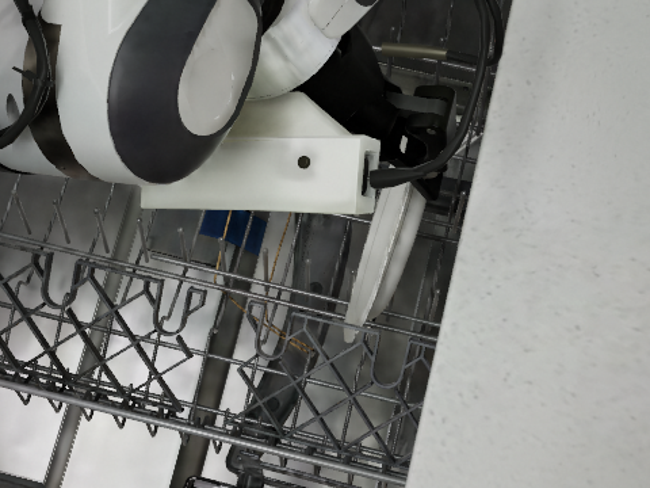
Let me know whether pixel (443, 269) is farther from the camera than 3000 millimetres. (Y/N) N
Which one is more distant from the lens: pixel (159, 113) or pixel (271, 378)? Pixel (271, 378) is further away.
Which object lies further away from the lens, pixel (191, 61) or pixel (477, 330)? pixel (477, 330)
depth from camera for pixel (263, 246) The depth is 1567 millimetres.
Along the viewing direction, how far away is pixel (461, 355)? Estimated at 828 millimetres.
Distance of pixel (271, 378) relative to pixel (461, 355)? roughly 350 millimetres
